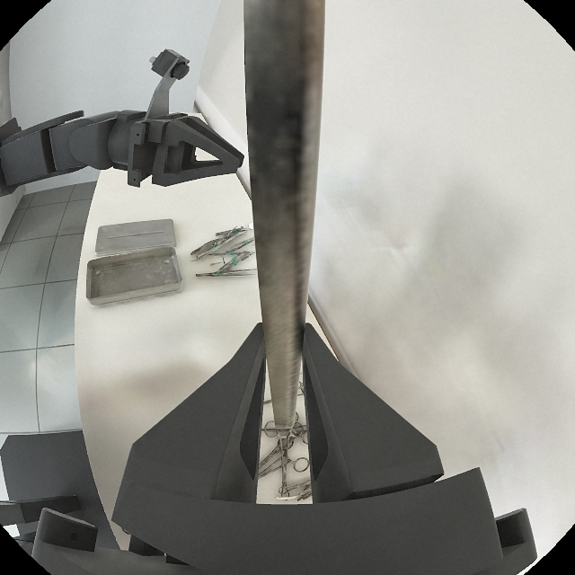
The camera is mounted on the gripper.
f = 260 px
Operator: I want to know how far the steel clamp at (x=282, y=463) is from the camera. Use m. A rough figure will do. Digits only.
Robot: 0.34
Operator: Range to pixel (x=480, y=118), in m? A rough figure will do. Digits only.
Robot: 0.21
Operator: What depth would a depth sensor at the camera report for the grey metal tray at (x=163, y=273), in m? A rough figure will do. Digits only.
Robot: 0.50
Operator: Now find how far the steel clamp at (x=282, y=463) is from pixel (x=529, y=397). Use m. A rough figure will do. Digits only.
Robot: 0.38
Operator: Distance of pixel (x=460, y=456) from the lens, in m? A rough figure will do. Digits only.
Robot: 0.29
